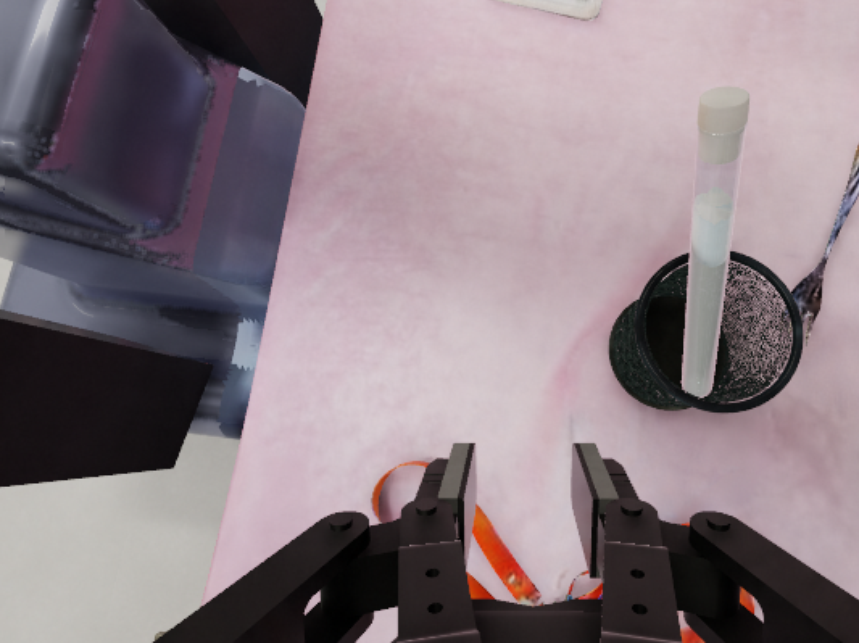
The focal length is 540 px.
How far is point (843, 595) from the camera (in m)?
0.10
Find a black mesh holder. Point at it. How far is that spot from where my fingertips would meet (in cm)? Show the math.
Where the fingertips would meet: pixel (524, 480), depth ≈ 16.6 cm
Black mesh holder: pixel (661, 310), depth ≈ 39.4 cm
Forward = object depth - fingertip depth = 39.4 - 16.6 = 22.8 cm
Right of the fingertips ≈ 10.6 cm
Down from the fingertips ≈ -5.7 cm
Straight-line distance = sqrt(forward^2 + right^2 + down^2) = sqrt(22.8^2 + 10.6^2 + (-5.7)^2) = 25.8 cm
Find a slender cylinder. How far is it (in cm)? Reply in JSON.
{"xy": [716, 149], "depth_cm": 23.7}
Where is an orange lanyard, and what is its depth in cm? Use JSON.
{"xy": [487, 532], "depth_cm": 36.5}
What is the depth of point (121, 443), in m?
0.60
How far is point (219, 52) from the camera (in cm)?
65.4
